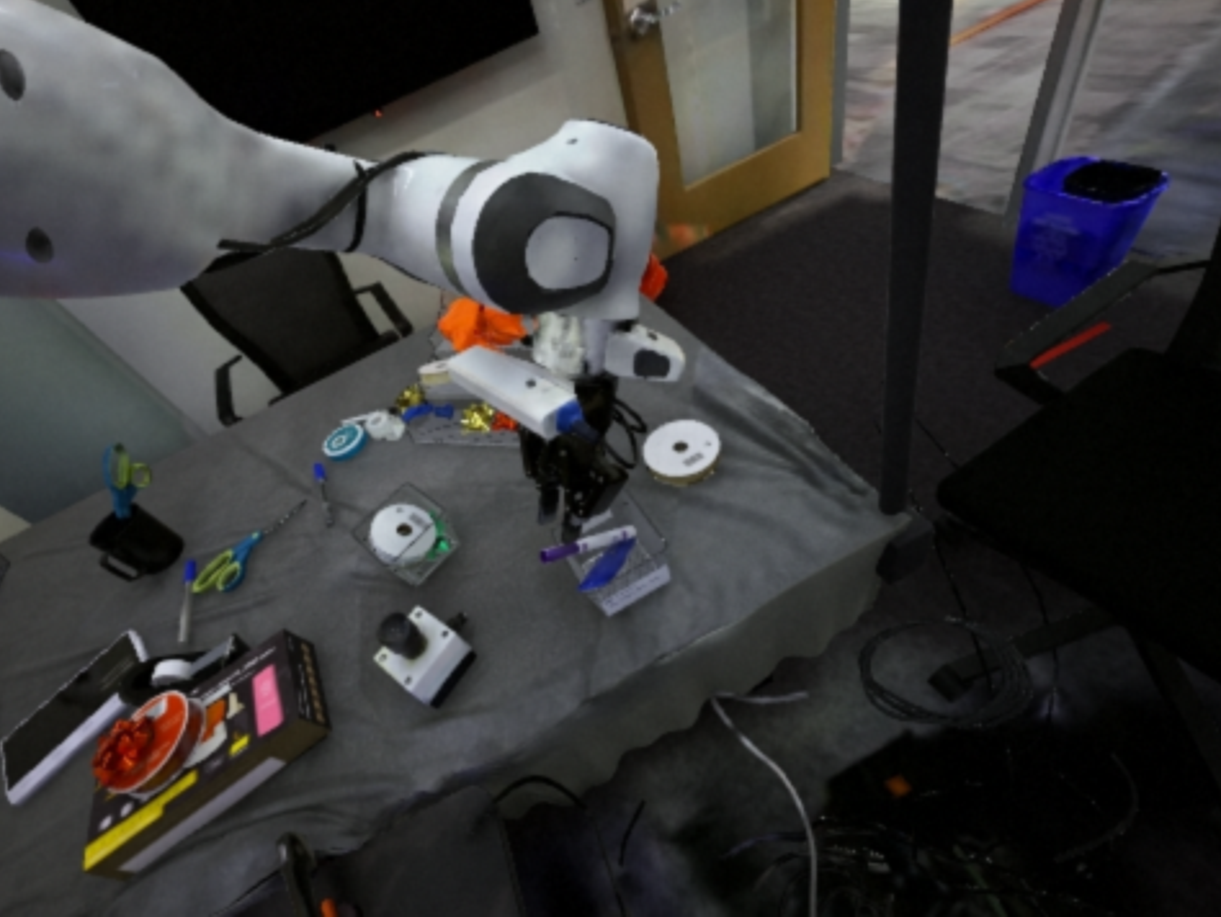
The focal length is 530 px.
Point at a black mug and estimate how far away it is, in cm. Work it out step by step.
Location: (145, 542)
Edges: (100, 522), (166, 569)
Size in pixels = √((166 − 100)² + (569 − 522)²) = 81 px
Physical size ≈ 12.7 cm
Distance from the camera = focal length × physical size / size in pixels = 530 × 12.7 / 81 = 83.1 cm
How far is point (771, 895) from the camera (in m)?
0.938
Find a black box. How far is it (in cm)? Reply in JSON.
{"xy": [264, 709], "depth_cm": 58.7}
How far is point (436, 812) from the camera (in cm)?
51.6
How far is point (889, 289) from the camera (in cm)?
41.2
